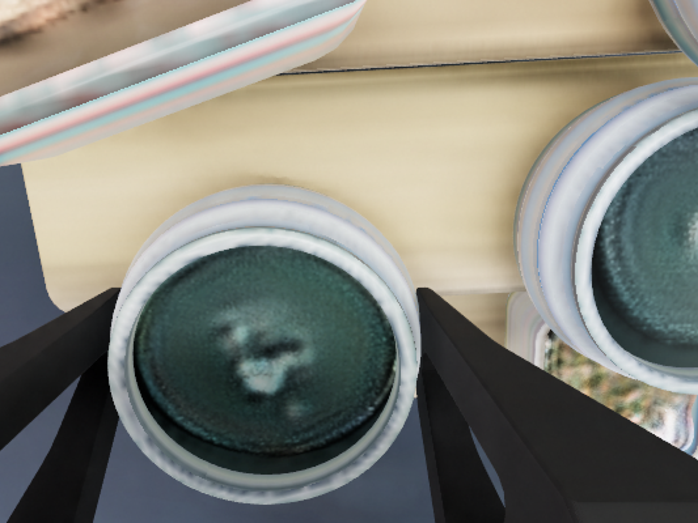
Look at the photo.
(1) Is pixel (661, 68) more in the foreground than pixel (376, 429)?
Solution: no
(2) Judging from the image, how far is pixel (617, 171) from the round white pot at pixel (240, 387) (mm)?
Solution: 80 millimeters
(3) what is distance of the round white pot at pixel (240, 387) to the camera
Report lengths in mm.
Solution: 116 millimeters
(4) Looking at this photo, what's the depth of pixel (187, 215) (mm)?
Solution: 113 millimeters
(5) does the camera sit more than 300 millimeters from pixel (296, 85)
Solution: no
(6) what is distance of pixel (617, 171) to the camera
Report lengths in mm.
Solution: 108 millimeters
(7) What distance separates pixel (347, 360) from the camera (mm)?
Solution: 116 millimeters
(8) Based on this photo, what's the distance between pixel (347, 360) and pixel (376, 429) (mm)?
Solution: 15 millimeters
